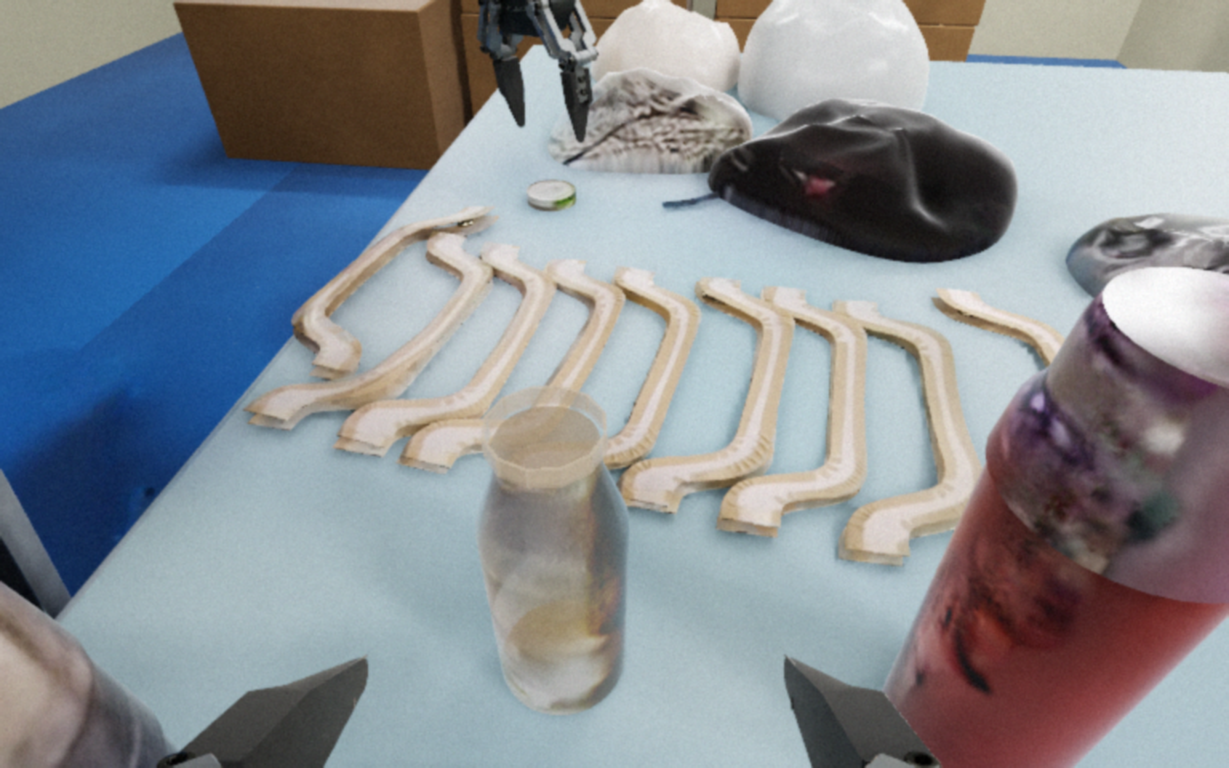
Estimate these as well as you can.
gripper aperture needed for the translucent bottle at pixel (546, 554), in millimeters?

61

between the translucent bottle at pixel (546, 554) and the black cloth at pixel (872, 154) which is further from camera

black cloth

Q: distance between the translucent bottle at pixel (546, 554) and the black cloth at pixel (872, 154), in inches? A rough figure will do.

23

